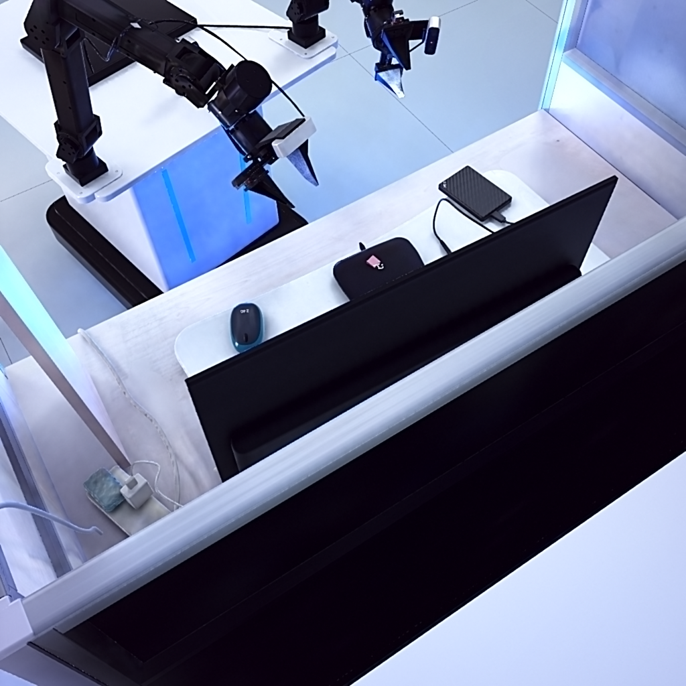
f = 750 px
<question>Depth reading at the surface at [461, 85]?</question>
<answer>about 2.82 m</answer>
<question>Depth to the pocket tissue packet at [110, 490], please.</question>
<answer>about 1.10 m</answer>
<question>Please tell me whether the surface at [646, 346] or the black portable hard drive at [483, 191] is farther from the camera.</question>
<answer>the black portable hard drive at [483, 191]</answer>
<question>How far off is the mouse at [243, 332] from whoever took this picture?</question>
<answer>about 1.21 m</answer>
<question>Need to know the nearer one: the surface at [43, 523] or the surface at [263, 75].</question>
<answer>the surface at [43, 523]</answer>
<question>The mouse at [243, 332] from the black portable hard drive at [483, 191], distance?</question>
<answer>about 0.53 m</answer>
